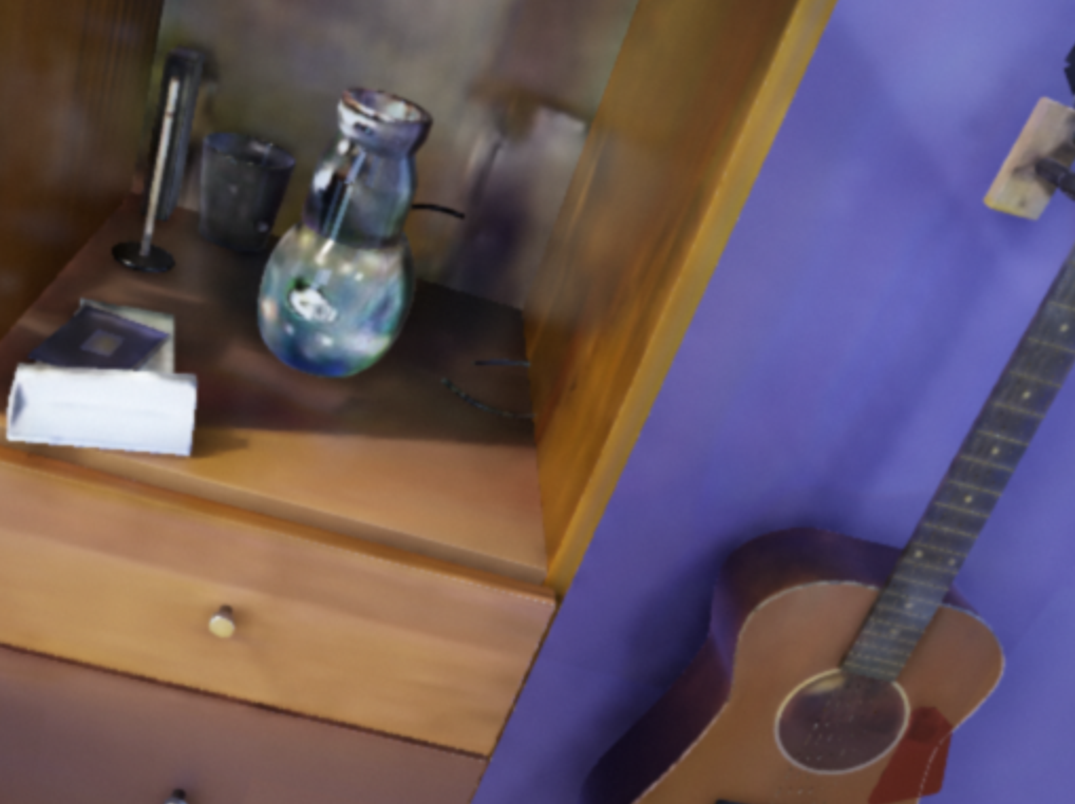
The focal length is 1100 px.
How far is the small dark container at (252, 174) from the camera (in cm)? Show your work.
True size ≈ 9.3 cm
Edge pixels: (243, 251), (250, 137)
Size in the image = √((250 − 243)² + (251 − 137)²) = 114 px
Depth = focal length × true size ÷ size in the image = 1100 × 9.3 ÷ 114 = 89.7 cm
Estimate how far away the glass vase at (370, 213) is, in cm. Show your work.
True size ≈ 18.3 cm
Edge pixels: (300, 371), (419, 105)
Size in the image = √((419 − 300)² + (371 − 105)²) = 291 px
Depth = focal length × true size ÷ size in the image = 1100 × 18.3 ÷ 291 = 69.2 cm
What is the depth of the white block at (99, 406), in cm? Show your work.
True size ≈ 9.3 cm
Edge pixels: (8, 399), (194, 415)
Size in the image = √((194 − 8)² + (415 − 399)²) = 187 px
Depth = focal length × true size ÷ size in the image = 1100 × 9.3 ÷ 187 = 54.7 cm
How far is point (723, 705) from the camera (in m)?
1.027
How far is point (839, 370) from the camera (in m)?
1.013
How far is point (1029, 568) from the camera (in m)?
1.132
